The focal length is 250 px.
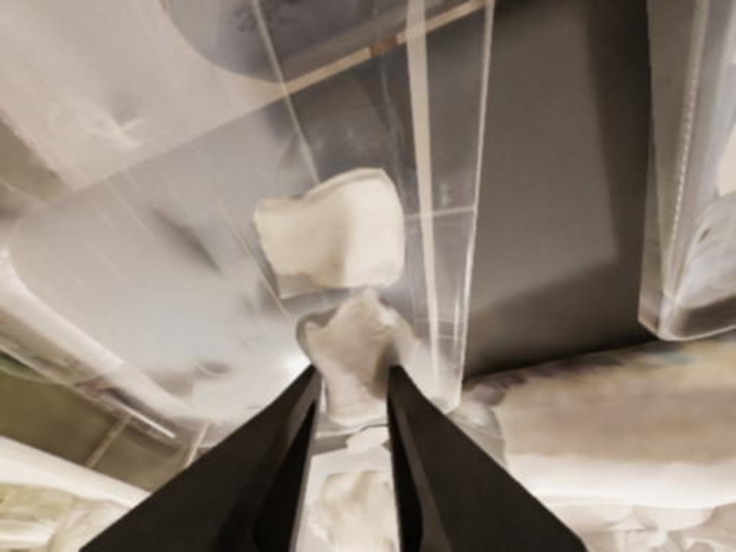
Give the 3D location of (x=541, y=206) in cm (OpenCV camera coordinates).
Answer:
(10.4, -4.2, 14.9)

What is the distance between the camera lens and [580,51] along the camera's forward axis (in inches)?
4.31

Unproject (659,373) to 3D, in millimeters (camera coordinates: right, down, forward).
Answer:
(210, 70, 179)

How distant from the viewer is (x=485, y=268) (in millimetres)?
173

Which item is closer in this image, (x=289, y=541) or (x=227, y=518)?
(x=227, y=518)

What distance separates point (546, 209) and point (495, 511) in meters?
0.16

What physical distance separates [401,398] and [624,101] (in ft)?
0.57

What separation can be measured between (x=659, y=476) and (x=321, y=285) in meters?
0.24

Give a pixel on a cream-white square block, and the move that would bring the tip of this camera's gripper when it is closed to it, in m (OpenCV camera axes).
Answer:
(314,255), offset (-0.020, -0.050, 0.010)

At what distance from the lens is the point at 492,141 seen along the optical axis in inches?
5.07

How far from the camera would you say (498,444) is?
188 millimetres

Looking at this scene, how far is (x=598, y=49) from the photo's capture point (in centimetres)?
10.9

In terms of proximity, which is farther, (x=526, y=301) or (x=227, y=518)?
(x=526, y=301)

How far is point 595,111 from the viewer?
122 mm

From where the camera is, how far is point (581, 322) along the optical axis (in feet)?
0.68

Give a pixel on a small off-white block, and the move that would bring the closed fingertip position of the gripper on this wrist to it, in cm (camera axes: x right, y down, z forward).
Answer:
(357, 339), offset (0.2, -1.8, -2.4)

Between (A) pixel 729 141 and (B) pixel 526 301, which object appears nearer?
(A) pixel 729 141

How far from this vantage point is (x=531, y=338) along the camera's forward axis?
0.22m
